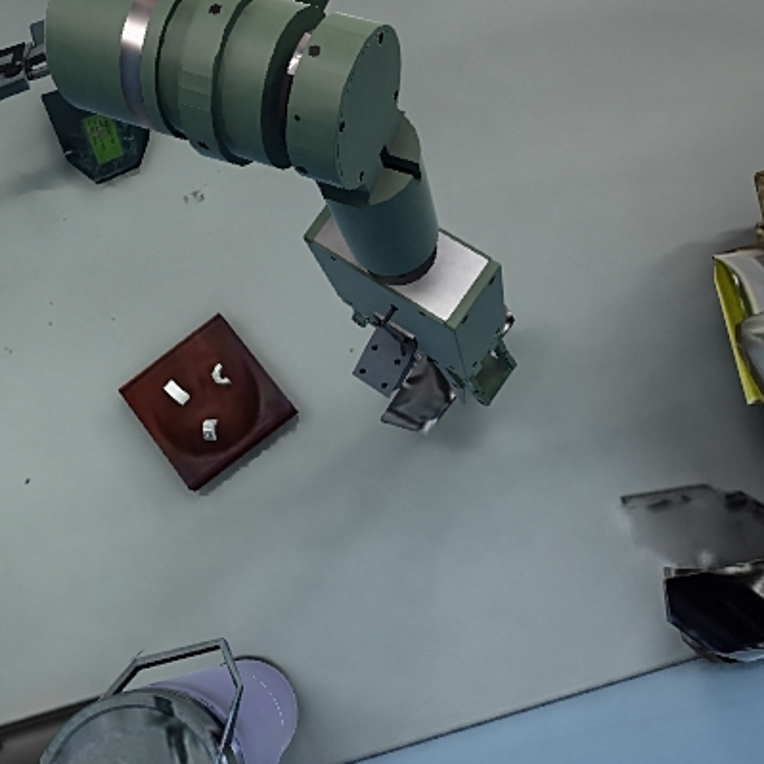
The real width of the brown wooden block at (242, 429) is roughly 102 mm.
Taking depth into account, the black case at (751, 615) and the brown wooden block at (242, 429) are 390 mm apart.
